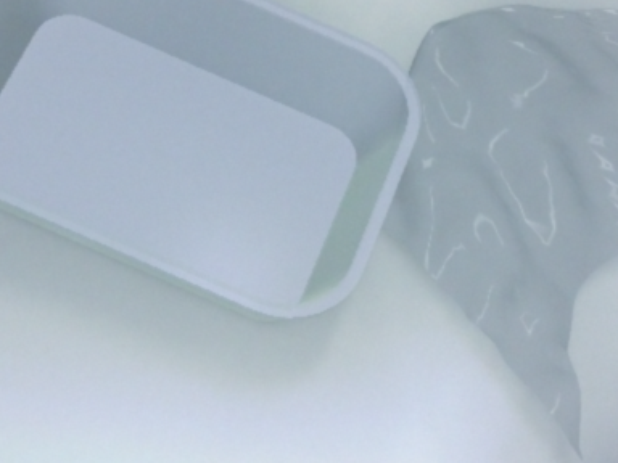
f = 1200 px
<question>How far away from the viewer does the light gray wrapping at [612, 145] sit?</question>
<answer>About 0.505 m from the camera.</answer>
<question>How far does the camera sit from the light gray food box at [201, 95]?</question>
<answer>That's 0.489 m.</answer>
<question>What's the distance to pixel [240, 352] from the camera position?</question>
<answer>That's 0.453 m.</answer>
